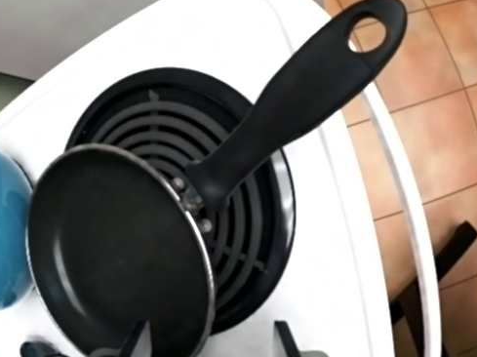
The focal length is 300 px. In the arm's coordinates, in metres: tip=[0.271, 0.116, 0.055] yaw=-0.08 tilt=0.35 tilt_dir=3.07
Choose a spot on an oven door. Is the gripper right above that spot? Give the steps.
Oven door: at (425, 284)
Where the gripper would land: (254, 278)
Error right in the picture ~ 0.158 m
Error up in the picture ~ -0.023 m
Picture right, in the arm's axes = (cos(yaw), sin(yaw)) = (cos(-0.08), sin(-0.08)) = (0.997, -0.080)
Picture up, in the arm's axes = (-sin(yaw), cos(yaw)) = (0.080, 0.997)
Move = error right * picture right + error up * picture up = 0.158 * (0.997, -0.080) + (-0.023) * (0.080, 0.997) = (0.156, -0.036) m
New position = tip + move = (0.271, 0.116) + (0.156, -0.036) = (0.427, 0.080) m
Length of the move = sqrt(0.156**2 + (-0.036)**2) = 0.160 m
Lined up (within 0.02 m)? 0.160 >= 0.02, so no
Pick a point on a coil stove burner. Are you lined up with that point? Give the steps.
Coil stove burner: at (253, 191)
Where the gripper would land: (254, 278)
Error right in the picture ~ 0.001 m
Error up in the picture ~ 0.071 m
Picture right, in the arm's axes = (cos(yaw), sin(yaw)) = (cos(-0.08), sin(-0.08)) = (0.997, -0.080)
Picture up, in the arm's axes = (-sin(yaw), cos(yaw)) = (0.080, 0.997)
Move = error right * picture right + error up * picture up = 0.001 * (0.997, -0.080) + 0.071 * (0.080, 0.997) = (0.007, 0.071) m
New position = tip + move = (0.271, 0.116) + (0.007, 0.071) = (0.278, 0.187) m
Length of the move = sqrt(0.007**2 + 0.071**2) = 0.071 m
Lined up (within 0.02 m)? 0.071 >= 0.02, so no
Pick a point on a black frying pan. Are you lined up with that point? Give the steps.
Black frying pan: at (79, 220)
Where the gripper would land: (254, 278)
Error right in the picture ~ -0.166 m
Error up in the picture ~ 0.036 m
Picture right, in the arm's axes = (cos(yaw), sin(yaw)) = (cos(-0.08), sin(-0.08)) = (0.997, -0.080)
Picture up, in the arm's axes = (-sin(yaw), cos(yaw)) = (0.080, 0.997)
Move = error right * picture right + error up * picture up = -0.166 * (0.997, -0.080) + 0.036 * (0.080, 0.997) = (-0.163, 0.049) m
New position = tip + move = (0.271, 0.116) + (-0.163, 0.049) = (0.108, 0.165) m
Length of the move = sqrt((-0.163)**2 + 0.049**2) = 0.170 m
Lined up (within 0.02 m)? 0.170 >= 0.02, so no
